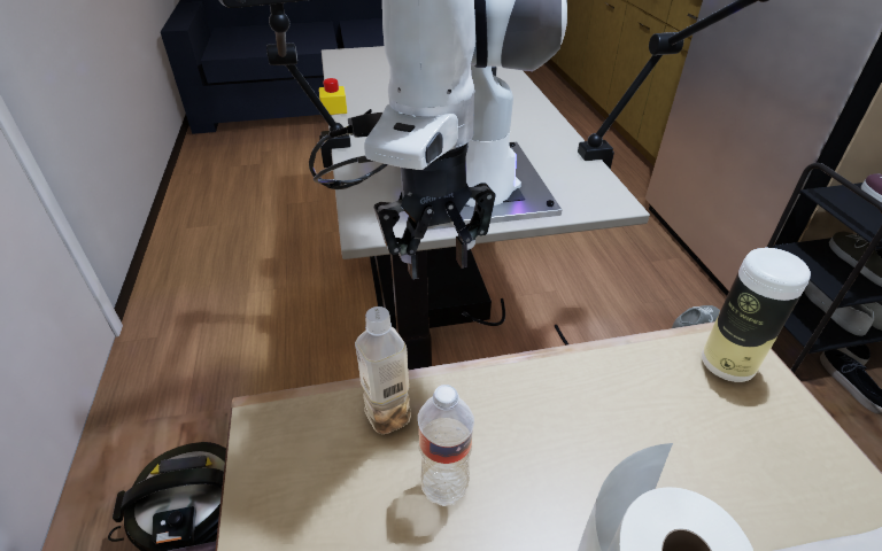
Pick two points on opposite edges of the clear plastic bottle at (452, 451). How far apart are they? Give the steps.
Real span ≈ 6.4 cm
Endpoints: (419, 451), (472, 451)
Apparent span = 472 − 419 = 53 px
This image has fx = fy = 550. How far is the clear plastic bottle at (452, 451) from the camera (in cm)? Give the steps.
Depth = focal length × real span ÷ apparent span = 550 × 6.4 ÷ 53 = 66.4 cm
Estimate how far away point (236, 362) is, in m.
1.904
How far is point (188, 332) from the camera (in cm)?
201.4
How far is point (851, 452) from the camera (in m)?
0.782
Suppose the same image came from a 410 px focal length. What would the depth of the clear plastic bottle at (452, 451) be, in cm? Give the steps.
Depth = focal length × real span ÷ apparent span = 410 × 6.4 ÷ 53 = 49.5 cm
